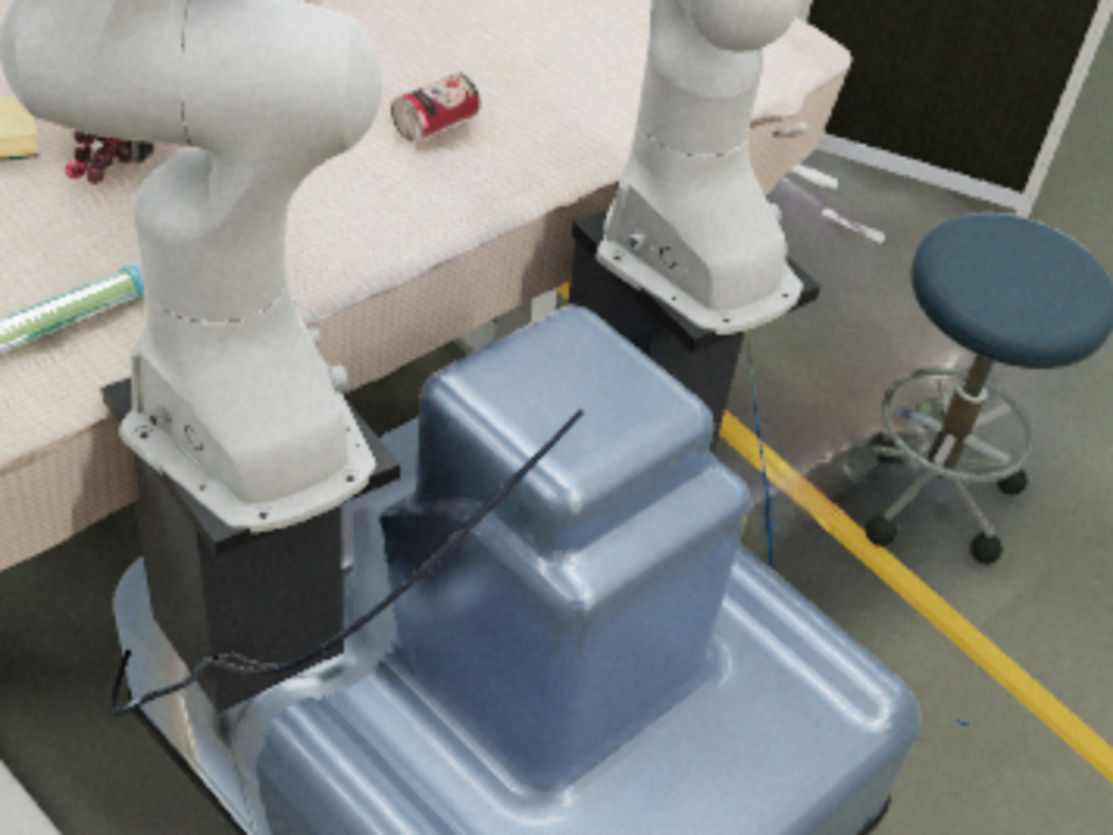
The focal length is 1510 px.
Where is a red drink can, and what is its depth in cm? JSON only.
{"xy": [445, 107], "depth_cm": 160.6}
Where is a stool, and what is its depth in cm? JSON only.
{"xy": [973, 264], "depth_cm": 209.6}
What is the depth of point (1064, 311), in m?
2.063
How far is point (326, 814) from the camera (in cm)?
147.9
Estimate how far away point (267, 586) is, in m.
1.413
